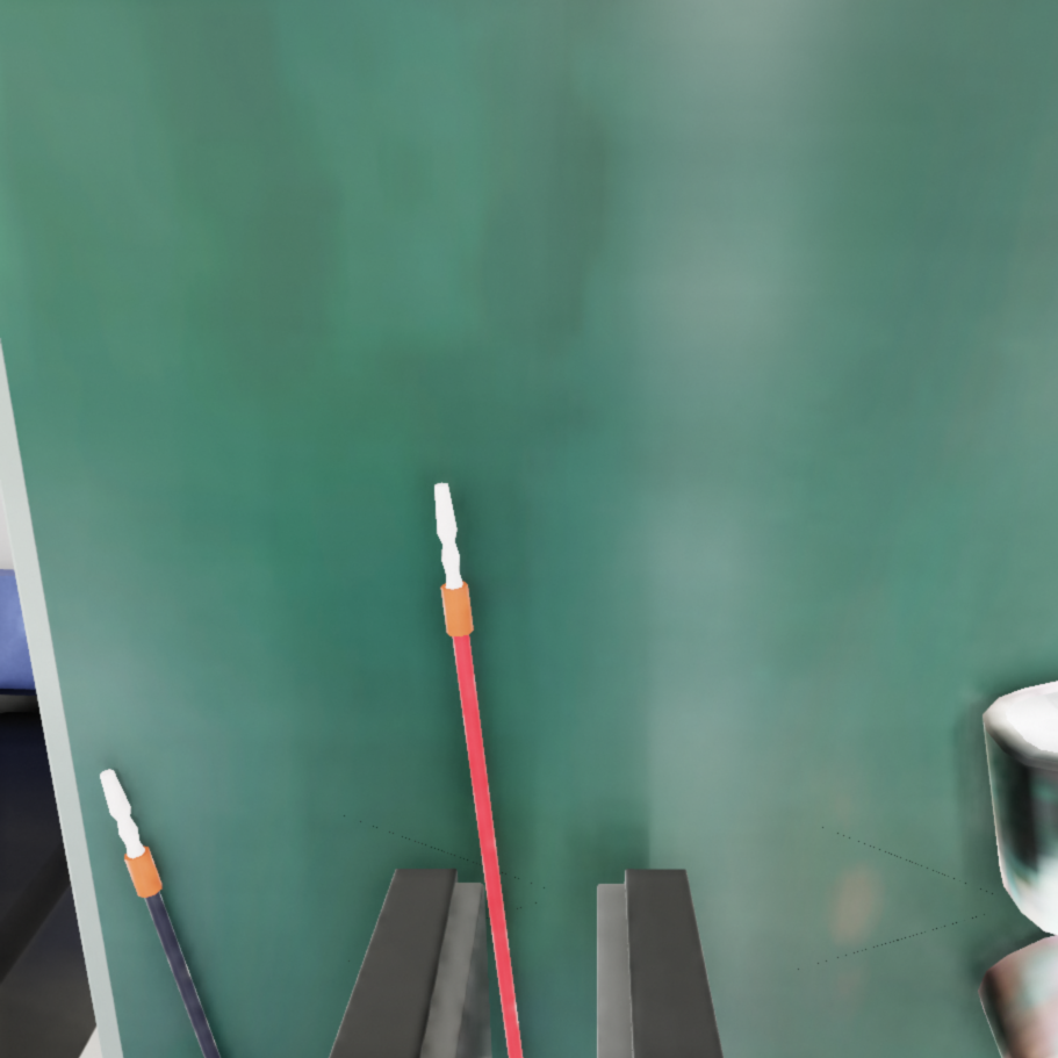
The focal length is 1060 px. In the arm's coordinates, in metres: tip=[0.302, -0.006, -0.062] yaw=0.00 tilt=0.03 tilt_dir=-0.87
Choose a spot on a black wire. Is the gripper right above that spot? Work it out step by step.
Black wire: at (151, 887)
Where the gripper would land: (547, 865)
Offset right in the picture ≈ -0.050 m
Offset up in the picture ≈ 0.000 m
Picture right, in the arm's axes = (cos(yaw), sin(yaw)) = (cos(0.00), sin(0.00)) = (1.000, 0.000)
Picture up, in the arm's axes = (-sin(yaw), cos(yaw)) = (0.000, 1.000)
Move = offset right × picture right + offset up × picture up = -0.050 × (1.000, 0.000) + 0.000 × (0.000, 1.000) = (-0.050, 0.000) m
New position = tip + move = (0.302, -0.006) + (-0.050, 0.000) = (0.252, -0.006) m
Distance to move = √((-0.050)² + 0.000²) = 0.050 m
Lined up (within 0.02 m)? 0.050 ≥ 0.02, so no
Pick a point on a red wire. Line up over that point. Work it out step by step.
Red wire: at (458, 588)
Where the gripper would land: (547, 865)
Offset right in the picture ≈ -0.009 m
Offset up in the picture ≈ 0.040 m
Picture right, in the arm's axes = (cos(yaw), sin(yaw)) = (cos(0.00), sin(0.00)) = (1.000, 0.000)
Picture up, in the arm's axes = (-sin(yaw), cos(yaw)) = (0.000, 1.000)
Move = offset right × picture right + offset up × picture up = -0.009 × (1.000, 0.000) + 0.040 × (0.000, 1.000) = (-0.009, 0.040) m
New position = tip + move = (0.302, -0.006) + (-0.009, 0.040) = (0.293, 0.034) m
Distance to move = √((-0.009)² + 0.040²) = 0.041 m
Already lined up (within 0.02 m)? 0.041 ≥ 0.02, so no
